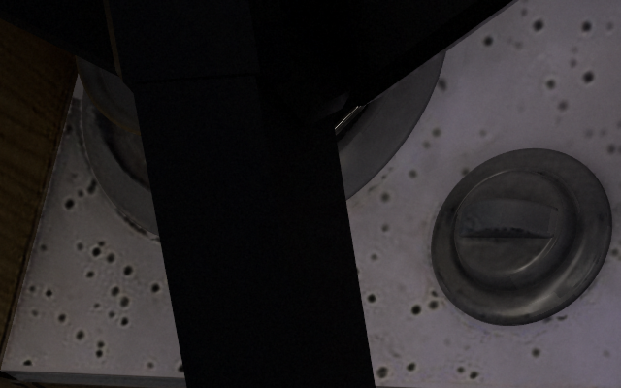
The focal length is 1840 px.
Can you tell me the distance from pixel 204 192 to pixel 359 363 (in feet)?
0.121

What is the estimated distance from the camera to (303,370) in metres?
0.257

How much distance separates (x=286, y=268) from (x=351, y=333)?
0.070 ft

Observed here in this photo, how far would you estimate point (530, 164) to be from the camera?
541mm

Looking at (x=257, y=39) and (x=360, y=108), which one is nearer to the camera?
(x=257, y=39)

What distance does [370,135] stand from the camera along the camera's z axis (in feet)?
1.869

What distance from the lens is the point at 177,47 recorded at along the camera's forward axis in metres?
0.252

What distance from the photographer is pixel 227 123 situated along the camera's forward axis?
252 millimetres

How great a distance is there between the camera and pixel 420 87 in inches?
22.53

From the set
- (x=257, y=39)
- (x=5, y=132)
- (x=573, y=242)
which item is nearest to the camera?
(x=257, y=39)

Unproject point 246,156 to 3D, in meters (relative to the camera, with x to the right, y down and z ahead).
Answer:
(-0.009, -0.005, 0.251)

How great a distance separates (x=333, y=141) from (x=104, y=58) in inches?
1.59

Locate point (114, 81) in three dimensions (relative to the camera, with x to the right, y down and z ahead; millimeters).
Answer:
(-63, -36, 587)

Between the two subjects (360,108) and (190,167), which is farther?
(360,108)

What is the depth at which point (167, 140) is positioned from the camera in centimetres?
25.7

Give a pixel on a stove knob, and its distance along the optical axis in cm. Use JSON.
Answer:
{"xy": [536, 217], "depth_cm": 52.1}

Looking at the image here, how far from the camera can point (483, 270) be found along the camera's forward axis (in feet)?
1.727
